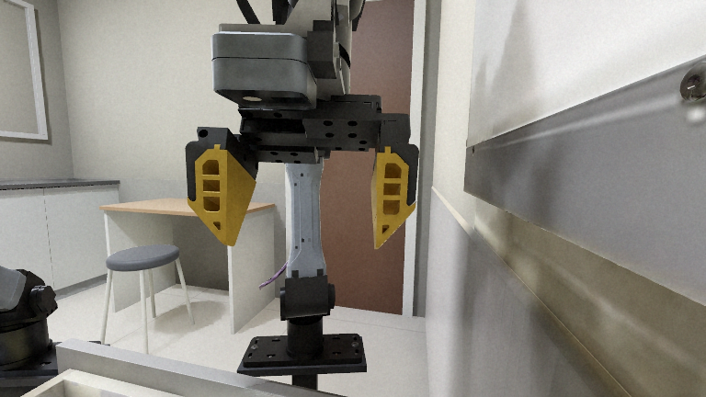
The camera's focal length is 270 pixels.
quick q: the spot at 647,214 under 30 mm from the cam? Answer yes or no.
Answer:
no
the depth at the spot at 485,117? Reply in plain English.
Answer:
The camera depth at the spot at 485,117 is 224 mm.
please estimate depth for the spot at 530,105
Reply in plain English.
Answer:
Along the camera's viewing axis, the spot at 530,105 is 136 mm out.
What's the range from the camera to the spot at 597,128? Reply in plain English.
Answer:
The distance from the camera to the spot at 597,128 comes out to 84 mm.
What's the camera's distance to the spot at 348,119? Reply in plain English.
Answer:
Looking through the camera, the spot at 348,119 is about 176 mm away.
i need the depth for the spot at 246,214
Reply in plain English.
Answer:
The spot at 246,214 appears at a camera distance of 1765 mm.
Guess how far the spot at 301,332 is from the lens. Reply in plain English.
Answer:
The spot at 301,332 lies at roughly 450 mm from the camera.
Now find how far the spot at 301,332 is from the spot at 485,117. Reply in plain English.
Answer:
A string stretched from the spot at 485,117 to the spot at 301,332 would measure 412 mm.
